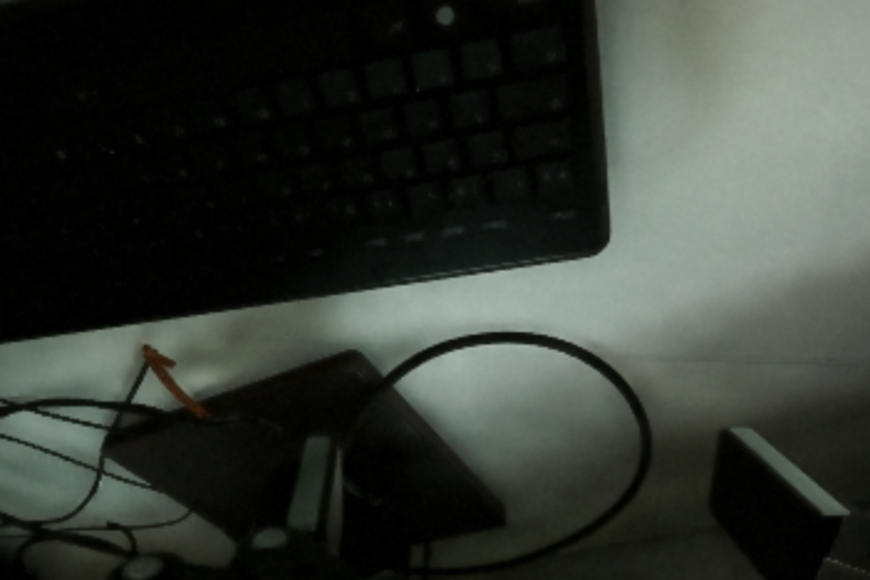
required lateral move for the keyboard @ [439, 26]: Left
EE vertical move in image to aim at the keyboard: Up
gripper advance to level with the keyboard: 130 mm
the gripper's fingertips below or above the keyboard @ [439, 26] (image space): Below
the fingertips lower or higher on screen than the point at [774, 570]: Higher
